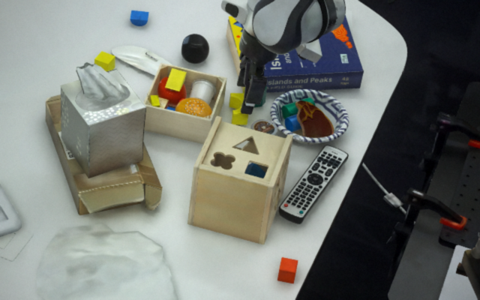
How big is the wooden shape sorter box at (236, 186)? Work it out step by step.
Physical size ≈ 19.0 cm
Edges: (224, 234), (251, 129)
Size in the image = √((251 - 224)² + (234 - 129)²) = 108 px
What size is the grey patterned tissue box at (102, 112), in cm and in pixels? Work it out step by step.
Physical size ≈ 18.7 cm
Edges: (102, 68), (104, 173)
Size in the image = √((104 - 102)² + (173 - 68)²) = 105 px
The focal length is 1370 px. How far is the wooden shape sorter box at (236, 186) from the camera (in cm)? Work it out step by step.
Distance = focal length · physical size / size in the image = 1370 · 19.0 / 108 = 241.0 cm
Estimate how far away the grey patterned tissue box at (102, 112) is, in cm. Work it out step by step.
Distance = focal length · physical size / size in the image = 1370 · 18.7 / 105 = 244.0 cm
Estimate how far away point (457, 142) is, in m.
2.414
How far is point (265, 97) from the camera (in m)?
2.656
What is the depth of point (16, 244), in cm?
232.5
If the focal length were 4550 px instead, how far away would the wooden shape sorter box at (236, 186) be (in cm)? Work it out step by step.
Distance = focal length · physical size / size in the image = 4550 · 19.0 / 108 = 800.5 cm
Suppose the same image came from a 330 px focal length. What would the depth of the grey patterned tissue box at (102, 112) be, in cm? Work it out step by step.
Distance = focal length · physical size / size in the image = 330 · 18.7 / 105 = 58.8 cm
